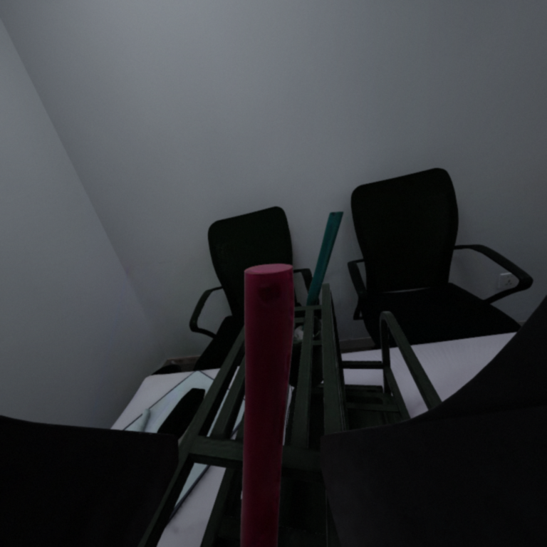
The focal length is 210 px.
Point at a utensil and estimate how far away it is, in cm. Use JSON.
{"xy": [265, 397], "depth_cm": 9.2}
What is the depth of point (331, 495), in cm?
6.5
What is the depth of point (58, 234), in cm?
109.9
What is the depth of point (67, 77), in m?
1.068
